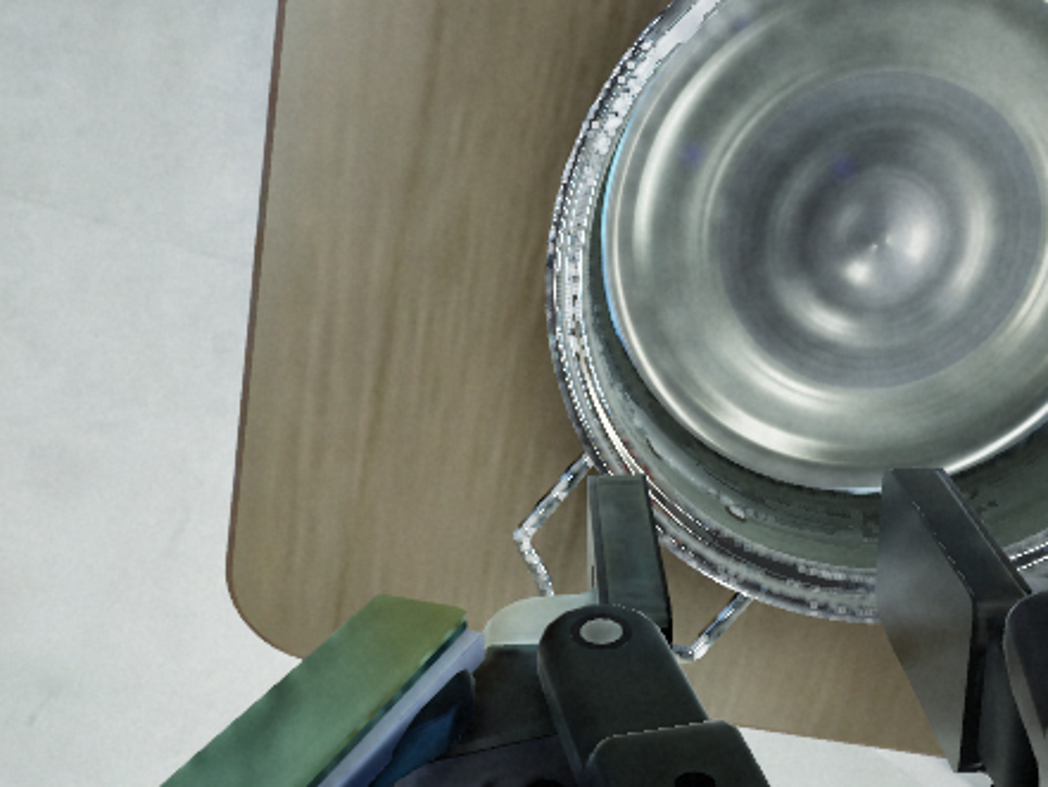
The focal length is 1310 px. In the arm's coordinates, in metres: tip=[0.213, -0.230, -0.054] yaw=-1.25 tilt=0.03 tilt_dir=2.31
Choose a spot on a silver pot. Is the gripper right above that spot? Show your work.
Silver pot: pixel (894, 269)
Spot straight below the gripper: (726, 413)
Error right in the image ≈ 0.026 m
Error up in the image ≈ 0.023 m
Image right, in the arm's axes = (cos(yaw), sin(yaw)) = (cos(-1.25), sin(-1.25)) = (0.315, -0.949)
Image up, in the arm's axes = (-sin(yaw), cos(yaw)) = (0.949, 0.315)
Move = error right × image right + error up × image up = 0.026 × (0.315, -0.949) + 0.023 × (0.949, 0.315) = (0.030, -0.017) m
New position = tip + move = (0.213, -0.230) + (0.030, -0.017) = (0.243, -0.247) m
Length of the move = √(0.030² + (-0.017)²) = 0.034 m
Lined up (within 0.02 m)? 0.034 ≥ 0.02, so no
